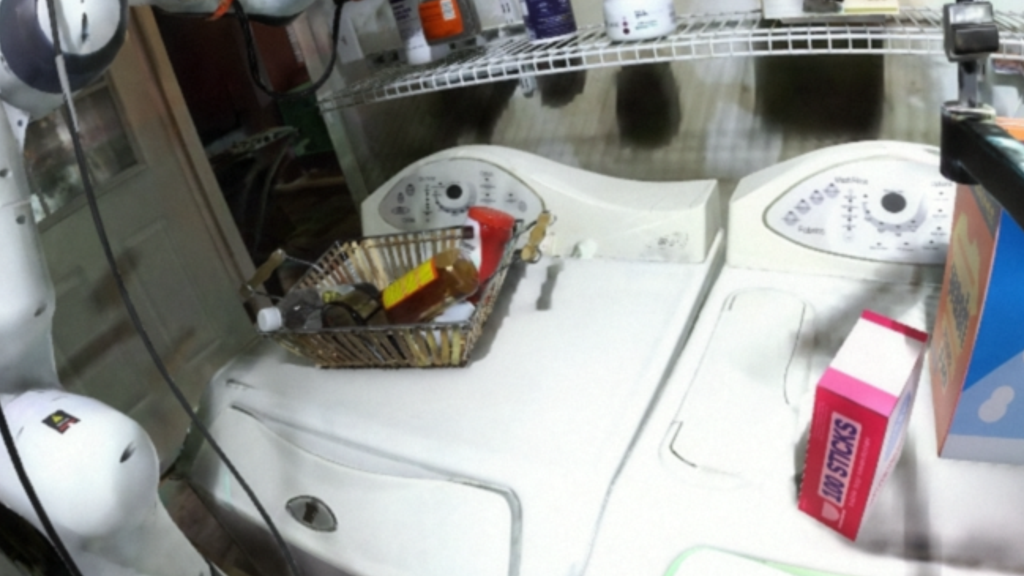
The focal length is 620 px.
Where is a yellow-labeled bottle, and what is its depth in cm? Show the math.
Pixel: (442, 281)
Edge pixels: (386, 312), (473, 263)
Size in pixels = √((473 - 386)² + (312 - 263)²) = 100 px
True size ≈ 13.3 cm
Depth = focal length · true size / size in pixels = 620 · 13.3 / 100 = 82.5 cm
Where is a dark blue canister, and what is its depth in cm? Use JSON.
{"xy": [545, 21], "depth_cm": 90.6}
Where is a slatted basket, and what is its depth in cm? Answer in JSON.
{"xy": [448, 357], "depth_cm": 79.3}
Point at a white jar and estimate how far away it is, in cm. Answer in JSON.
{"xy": [652, 16], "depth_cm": 73.5}
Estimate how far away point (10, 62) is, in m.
0.298
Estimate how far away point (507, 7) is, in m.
1.093
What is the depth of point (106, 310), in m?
1.754
